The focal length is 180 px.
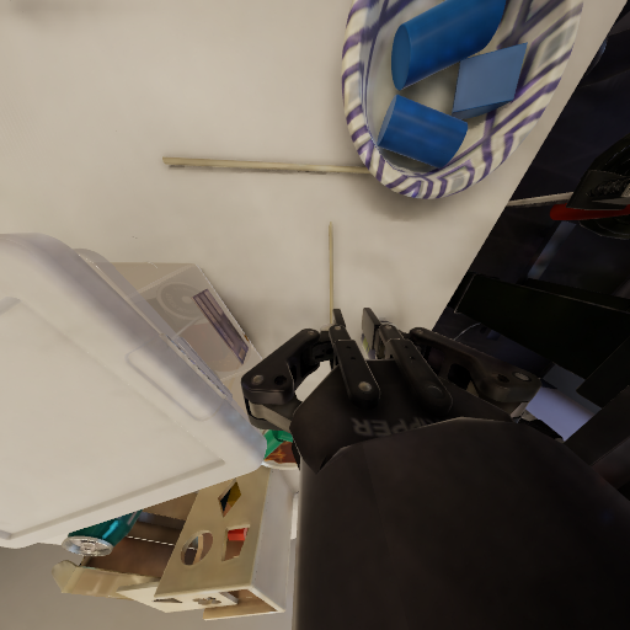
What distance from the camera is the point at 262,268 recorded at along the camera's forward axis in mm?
211

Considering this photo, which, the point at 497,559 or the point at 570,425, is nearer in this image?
the point at 497,559

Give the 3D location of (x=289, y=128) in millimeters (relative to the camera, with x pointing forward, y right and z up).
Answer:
(162, -22, 163)

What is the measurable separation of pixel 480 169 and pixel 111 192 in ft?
1.078

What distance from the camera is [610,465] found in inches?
4.94

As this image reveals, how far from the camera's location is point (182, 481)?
15.4cm

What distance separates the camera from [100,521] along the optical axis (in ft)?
0.586

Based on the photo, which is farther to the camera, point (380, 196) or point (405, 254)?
point (405, 254)

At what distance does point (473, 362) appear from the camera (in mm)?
93

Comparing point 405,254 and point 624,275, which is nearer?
point 405,254

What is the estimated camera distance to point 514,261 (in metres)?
0.956

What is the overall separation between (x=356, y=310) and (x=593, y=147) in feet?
4.631

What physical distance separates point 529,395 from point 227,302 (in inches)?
9.96

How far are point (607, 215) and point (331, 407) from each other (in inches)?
12.15

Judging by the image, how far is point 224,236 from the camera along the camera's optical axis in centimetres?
19.6

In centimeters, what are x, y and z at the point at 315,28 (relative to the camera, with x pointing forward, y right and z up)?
(13.9, 0.0, 21.5)

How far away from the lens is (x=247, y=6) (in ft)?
0.439
